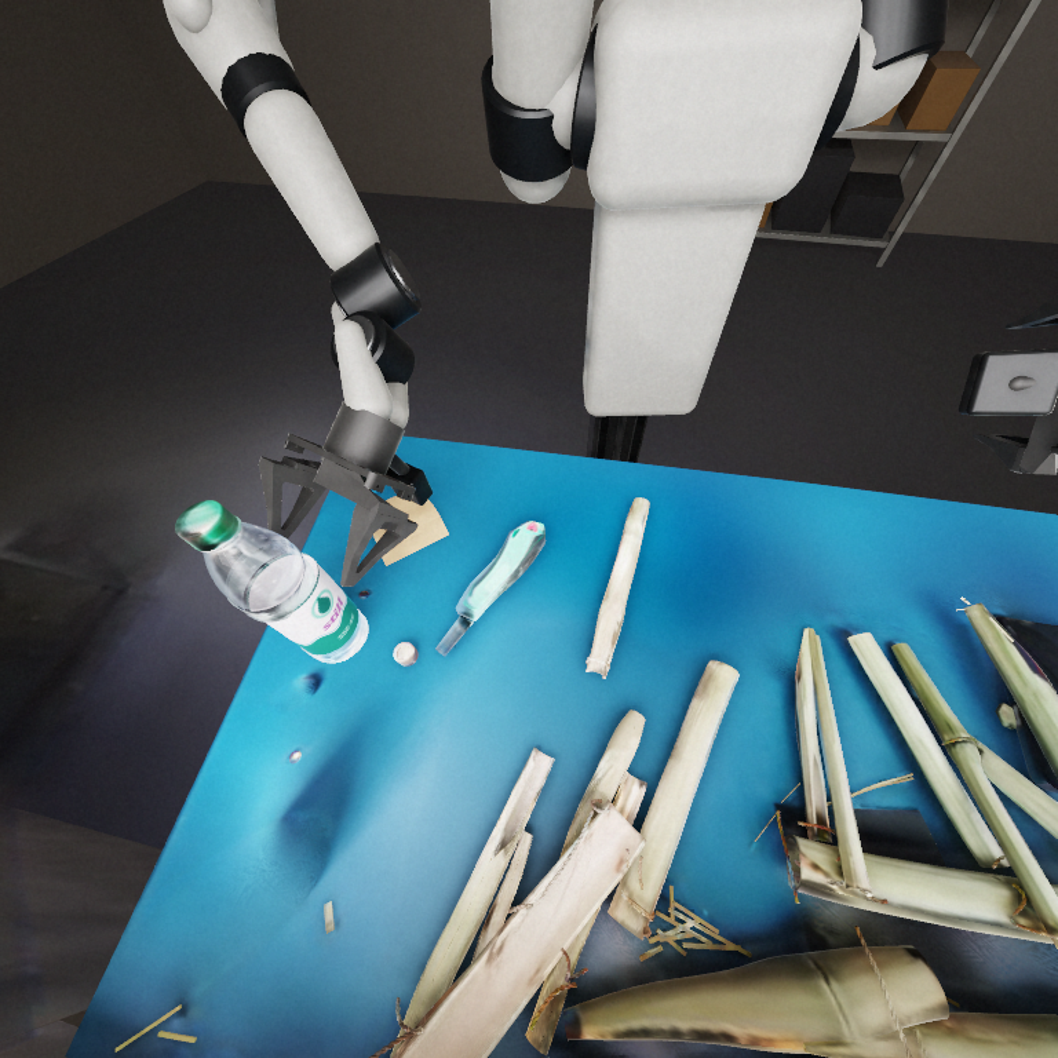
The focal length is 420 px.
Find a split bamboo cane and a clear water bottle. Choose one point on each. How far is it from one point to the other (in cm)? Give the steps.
Split bamboo cane: pixel (467, 918), depth ≈ 31.4 cm
Clear water bottle: pixel (237, 566), depth ≈ 30.7 cm
Offset in the image plane ≈ 31.0 cm
Depth offset = 31.4 - 30.7 = 0.7 cm
Straight-line distance = √(offset in the image plane² + depth offset²) = √(31.0² + 0.7²) = 31.0 cm
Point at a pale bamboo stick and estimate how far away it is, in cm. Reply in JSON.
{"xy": [660, 835], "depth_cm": 33.0}
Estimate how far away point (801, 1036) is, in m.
0.26
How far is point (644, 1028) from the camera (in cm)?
27.1
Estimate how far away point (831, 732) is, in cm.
36.5
